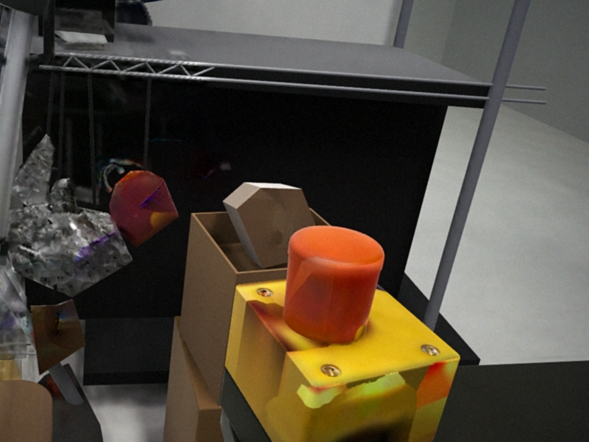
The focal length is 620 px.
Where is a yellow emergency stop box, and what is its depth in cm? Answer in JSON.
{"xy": [322, 350], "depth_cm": 23.7}
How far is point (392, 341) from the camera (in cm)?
24.9
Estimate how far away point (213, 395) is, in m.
0.949
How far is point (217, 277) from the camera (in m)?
0.910
